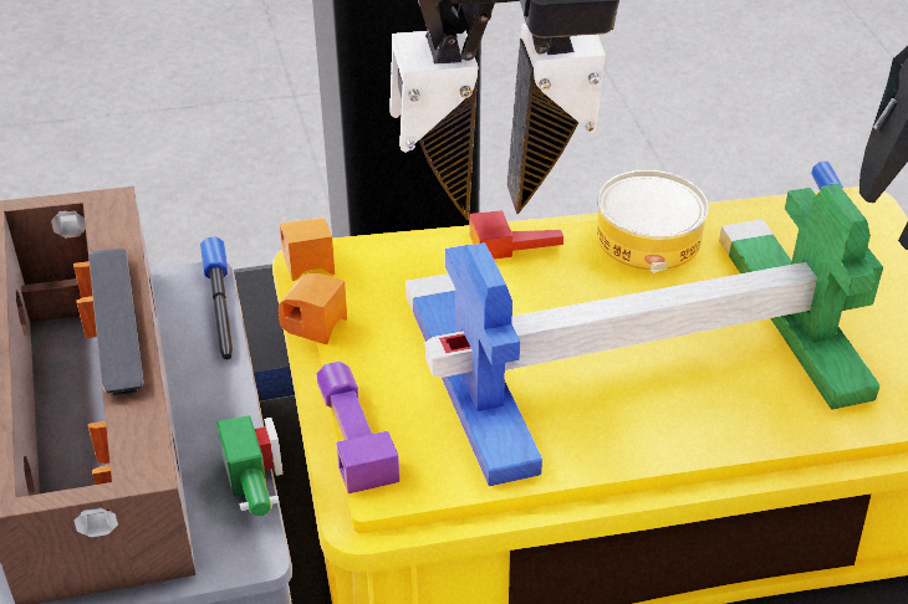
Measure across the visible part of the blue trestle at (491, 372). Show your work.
Physical size ≈ 13.3 cm
Edge pixels: (445, 266), (536, 475)
Apparent size = √((536 − 445)² + (475 − 266)²) = 228 px
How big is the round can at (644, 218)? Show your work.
Physical size ≈ 7.2 cm
Edge pixels: (598, 209), (703, 231)
Apparent size = √((703 − 598)² + (231 − 209)²) = 107 px
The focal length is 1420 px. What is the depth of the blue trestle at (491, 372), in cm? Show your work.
Depth = focal length × physical size / apparent size = 1420 × 13.3 / 228 = 82.8 cm
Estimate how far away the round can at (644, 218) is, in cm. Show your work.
Depth = focal length × physical size / apparent size = 1420 × 7.2 / 107 = 95.6 cm
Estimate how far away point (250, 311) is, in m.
1.81
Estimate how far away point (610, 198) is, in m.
0.95
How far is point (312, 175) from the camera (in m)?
2.46
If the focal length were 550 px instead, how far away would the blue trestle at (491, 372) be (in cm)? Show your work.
Depth = focal length × physical size / apparent size = 550 × 13.3 / 228 = 32.1 cm
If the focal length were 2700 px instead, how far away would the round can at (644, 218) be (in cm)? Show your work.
Depth = focal length × physical size / apparent size = 2700 × 7.2 / 107 = 181.7 cm
